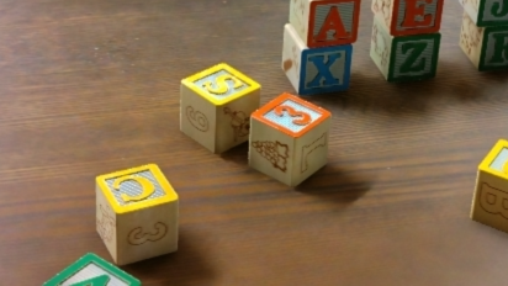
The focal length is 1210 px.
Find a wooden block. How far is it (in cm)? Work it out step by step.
Position in the image: (226, 100)
Edges: (218, 153), (222, 64)
Size in pixels = sqrt((222 - 218)**2 + (153 - 64)**2) = 89 px
True size ~ 4.9 cm
Distance = focal length * true size / size in pixels = 1210 * 4.9 / 89 = 66.6 cm
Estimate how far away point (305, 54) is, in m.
0.658
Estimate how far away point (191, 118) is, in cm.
62.4
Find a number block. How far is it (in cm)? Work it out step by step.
Position in the image: (286, 139)
Edges: (284, 183), (292, 96)
Size in pixels = sqrt((292 - 284)**2 + (183 - 96)**2) = 87 px
True size ~ 4.5 cm
Distance = focal length * true size / size in pixels = 1210 * 4.5 / 87 = 62.6 cm
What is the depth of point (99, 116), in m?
0.645
